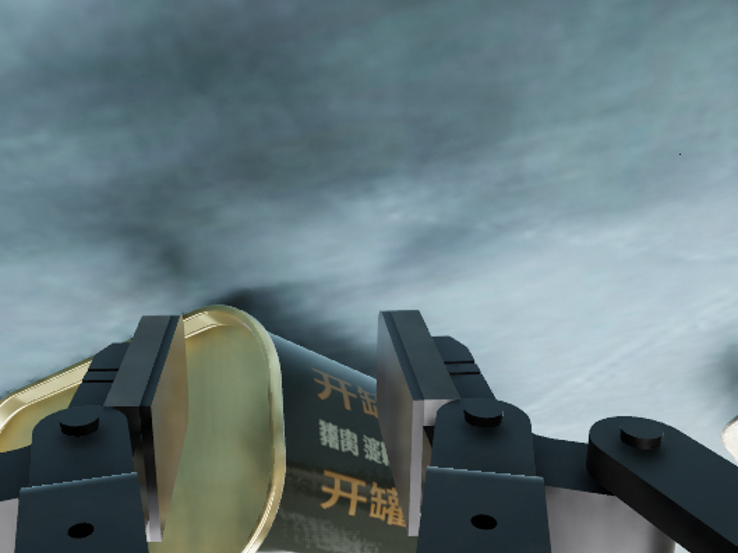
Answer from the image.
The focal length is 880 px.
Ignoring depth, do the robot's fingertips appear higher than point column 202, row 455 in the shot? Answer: Yes.
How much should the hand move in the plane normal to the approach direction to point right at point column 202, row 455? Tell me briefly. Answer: You'd move 15 millimeters left and 21 millimeters down.
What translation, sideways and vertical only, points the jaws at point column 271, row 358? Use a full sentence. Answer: For a straight-on approach to point column 271, row 358, shift the end effector 2 millimeters left and 1 millimeter up.
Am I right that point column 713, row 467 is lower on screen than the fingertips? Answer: Yes.
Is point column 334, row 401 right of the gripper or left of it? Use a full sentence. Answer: To reach point column 334, row 401, the hand has to go right.
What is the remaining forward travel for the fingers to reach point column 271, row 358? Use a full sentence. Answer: The remaining forward travel before the fingers are even with point column 271, row 358 is 6 millimeters.
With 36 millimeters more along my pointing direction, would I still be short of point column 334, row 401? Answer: No
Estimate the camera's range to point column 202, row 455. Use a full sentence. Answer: Seen from the camera, point column 202, row 455 lies at a depth of 168 millimeters.
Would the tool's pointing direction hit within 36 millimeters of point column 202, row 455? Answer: Yes
